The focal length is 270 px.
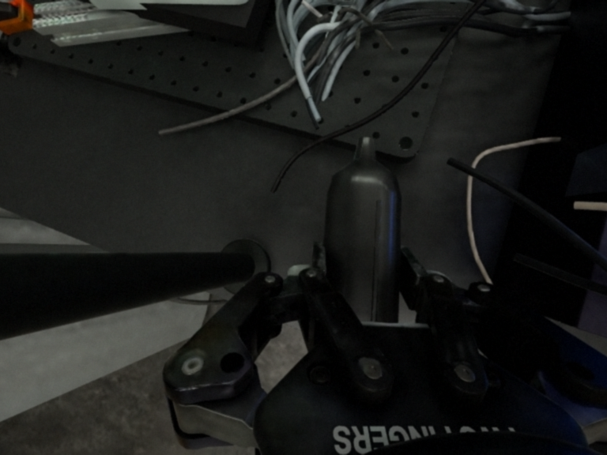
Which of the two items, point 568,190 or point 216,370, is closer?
point 216,370

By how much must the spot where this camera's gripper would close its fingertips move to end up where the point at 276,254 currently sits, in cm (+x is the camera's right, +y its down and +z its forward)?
(-5.9, 0.6, 8.0)

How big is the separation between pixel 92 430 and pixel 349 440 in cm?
161.8

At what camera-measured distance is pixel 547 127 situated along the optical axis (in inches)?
7.42

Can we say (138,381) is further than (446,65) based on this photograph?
Yes

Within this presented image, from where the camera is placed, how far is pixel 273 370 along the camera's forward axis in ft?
3.419

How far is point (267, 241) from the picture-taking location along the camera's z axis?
0.253 metres

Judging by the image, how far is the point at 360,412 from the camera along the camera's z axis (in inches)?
2.60

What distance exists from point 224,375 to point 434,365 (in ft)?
0.200

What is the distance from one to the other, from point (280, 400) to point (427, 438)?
41 mm

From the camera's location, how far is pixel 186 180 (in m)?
0.277

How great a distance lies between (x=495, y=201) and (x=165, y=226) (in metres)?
0.305

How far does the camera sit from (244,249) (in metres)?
0.246

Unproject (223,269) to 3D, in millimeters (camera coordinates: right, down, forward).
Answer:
(-55, 30, 192)

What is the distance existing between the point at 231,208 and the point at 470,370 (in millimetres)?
232

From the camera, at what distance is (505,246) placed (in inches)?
7.83

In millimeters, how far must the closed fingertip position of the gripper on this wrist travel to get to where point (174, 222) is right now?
195

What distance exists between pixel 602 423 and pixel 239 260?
20.4 cm

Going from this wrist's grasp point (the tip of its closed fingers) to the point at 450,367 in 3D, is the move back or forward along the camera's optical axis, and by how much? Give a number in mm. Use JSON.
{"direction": "back", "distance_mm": 100}

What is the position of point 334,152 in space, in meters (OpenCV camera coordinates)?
(0.030, -0.070, 0.245)

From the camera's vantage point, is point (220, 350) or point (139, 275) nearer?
point (220, 350)

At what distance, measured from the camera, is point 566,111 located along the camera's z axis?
171 mm

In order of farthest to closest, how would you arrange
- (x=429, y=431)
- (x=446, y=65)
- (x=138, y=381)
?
1. (x=138, y=381)
2. (x=446, y=65)
3. (x=429, y=431)

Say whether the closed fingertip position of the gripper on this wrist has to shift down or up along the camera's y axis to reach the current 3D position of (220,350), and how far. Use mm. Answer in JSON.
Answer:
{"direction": "down", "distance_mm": 17}

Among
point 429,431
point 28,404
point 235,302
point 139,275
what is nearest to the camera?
point 429,431

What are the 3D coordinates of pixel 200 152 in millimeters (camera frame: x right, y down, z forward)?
(-101, -74, 276)

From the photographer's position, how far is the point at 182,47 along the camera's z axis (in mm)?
271
